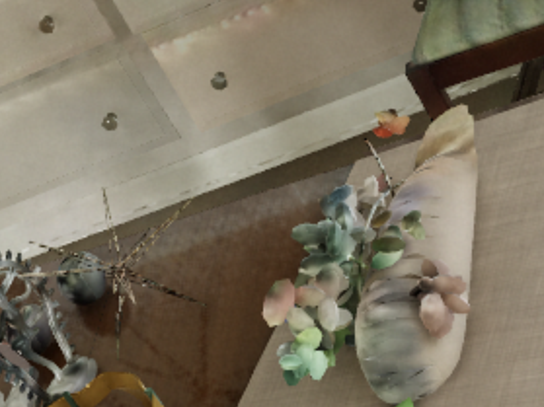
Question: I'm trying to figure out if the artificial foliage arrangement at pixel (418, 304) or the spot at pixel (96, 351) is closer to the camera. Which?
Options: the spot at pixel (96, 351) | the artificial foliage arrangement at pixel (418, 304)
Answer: the artificial foliage arrangement at pixel (418, 304)

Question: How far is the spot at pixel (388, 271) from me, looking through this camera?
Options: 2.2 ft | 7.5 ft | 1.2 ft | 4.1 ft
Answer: 7.5 ft

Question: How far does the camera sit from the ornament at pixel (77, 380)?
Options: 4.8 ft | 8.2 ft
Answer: 8.2 ft

